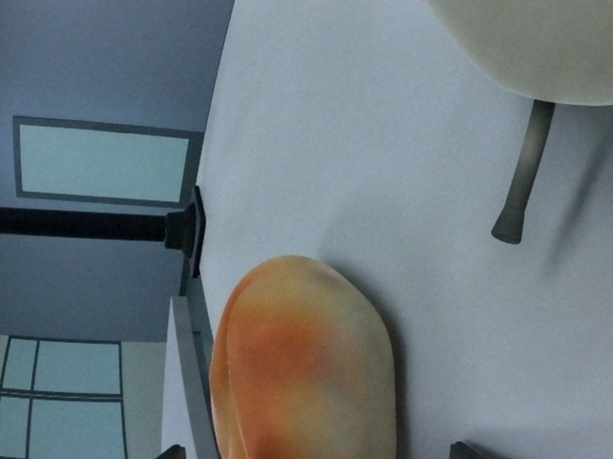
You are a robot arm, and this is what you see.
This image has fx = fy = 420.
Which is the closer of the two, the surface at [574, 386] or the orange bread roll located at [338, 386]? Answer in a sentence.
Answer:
When the surface at [574, 386] and the orange bread roll located at [338, 386] are compared by distance to the camera, the closer is the surface at [574, 386].
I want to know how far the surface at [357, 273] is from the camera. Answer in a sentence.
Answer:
Seen from the camera, the surface at [357, 273] lies at a depth of 137 millimeters.
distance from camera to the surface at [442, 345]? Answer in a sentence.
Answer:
Looking through the camera, the surface at [442, 345] is about 98 millimeters away.
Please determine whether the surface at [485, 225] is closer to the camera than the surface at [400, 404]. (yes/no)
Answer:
yes
